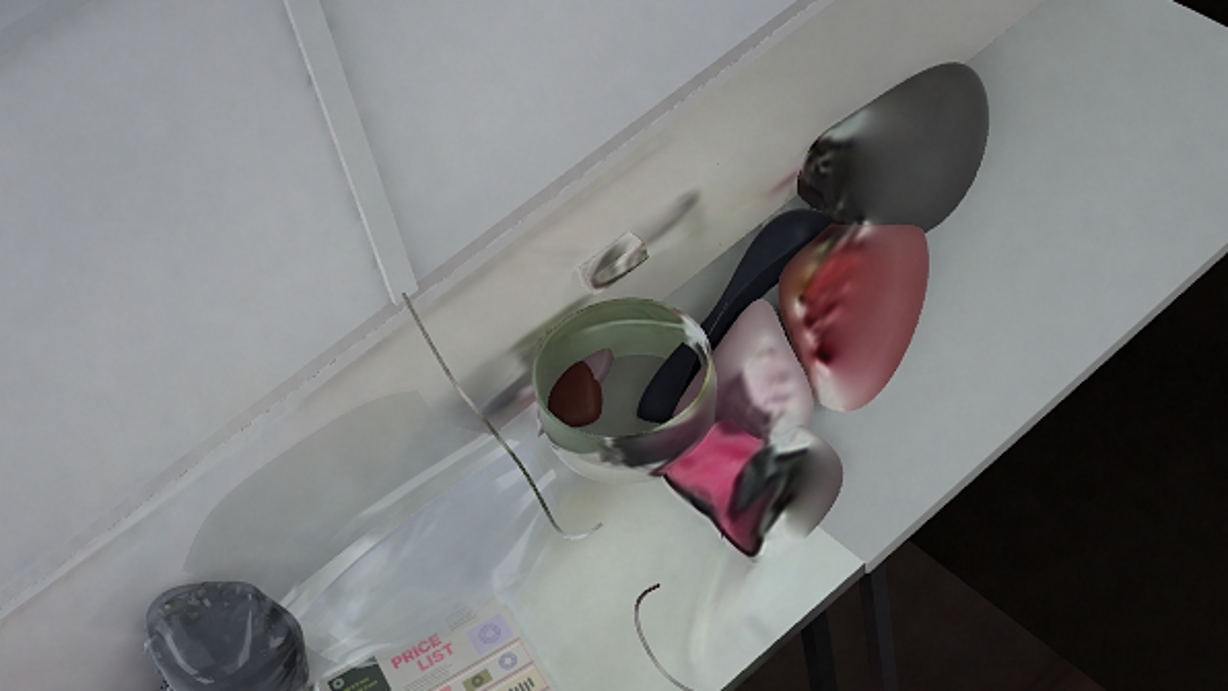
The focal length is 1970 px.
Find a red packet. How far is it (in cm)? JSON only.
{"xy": [829, 322], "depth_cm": 306.4}
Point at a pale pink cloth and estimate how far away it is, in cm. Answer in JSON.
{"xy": [769, 382], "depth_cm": 298.7}
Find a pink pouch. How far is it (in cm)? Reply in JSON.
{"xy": [746, 473], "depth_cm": 291.6}
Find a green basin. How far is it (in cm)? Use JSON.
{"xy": [650, 452], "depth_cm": 291.2}
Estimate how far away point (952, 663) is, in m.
3.51
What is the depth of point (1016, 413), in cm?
293.6
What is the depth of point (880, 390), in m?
3.01
